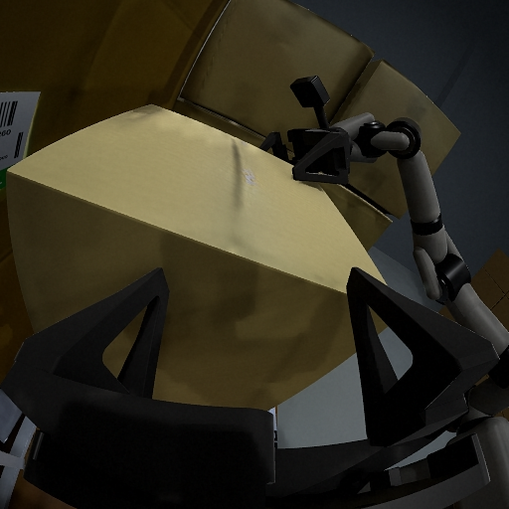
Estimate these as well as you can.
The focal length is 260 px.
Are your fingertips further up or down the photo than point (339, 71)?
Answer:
down
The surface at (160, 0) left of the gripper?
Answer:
yes
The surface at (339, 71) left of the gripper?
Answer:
no
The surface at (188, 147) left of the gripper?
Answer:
yes
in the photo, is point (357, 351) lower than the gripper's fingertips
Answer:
yes
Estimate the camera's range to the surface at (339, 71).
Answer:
35.7 cm
